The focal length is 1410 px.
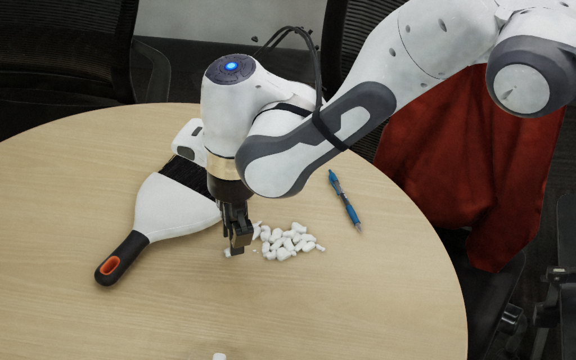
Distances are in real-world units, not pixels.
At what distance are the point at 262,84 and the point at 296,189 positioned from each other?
0.154 m

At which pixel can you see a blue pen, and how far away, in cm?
(332, 177), 230.1 cm

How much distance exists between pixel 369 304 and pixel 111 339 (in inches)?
15.38

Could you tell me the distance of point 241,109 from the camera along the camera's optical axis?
6.312 ft

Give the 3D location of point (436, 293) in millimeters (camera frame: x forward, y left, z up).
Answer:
(2152, -227, -174)

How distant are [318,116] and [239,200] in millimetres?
296

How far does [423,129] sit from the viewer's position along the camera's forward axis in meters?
2.412

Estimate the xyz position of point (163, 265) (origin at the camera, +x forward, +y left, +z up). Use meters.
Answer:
(2.177, 0.193, -0.132)

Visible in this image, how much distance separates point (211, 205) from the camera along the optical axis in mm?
2227

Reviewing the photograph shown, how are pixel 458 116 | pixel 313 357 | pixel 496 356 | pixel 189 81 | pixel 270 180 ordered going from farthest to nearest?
pixel 189 81
pixel 496 356
pixel 458 116
pixel 313 357
pixel 270 180

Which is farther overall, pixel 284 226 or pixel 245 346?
pixel 284 226

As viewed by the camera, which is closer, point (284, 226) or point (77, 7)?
point (284, 226)

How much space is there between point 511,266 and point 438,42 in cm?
88.2

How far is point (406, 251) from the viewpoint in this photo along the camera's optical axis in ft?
7.246

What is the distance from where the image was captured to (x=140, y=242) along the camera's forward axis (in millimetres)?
2167

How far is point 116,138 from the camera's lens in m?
2.366

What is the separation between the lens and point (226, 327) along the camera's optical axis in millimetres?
2097

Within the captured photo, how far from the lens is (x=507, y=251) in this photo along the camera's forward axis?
8.129 feet
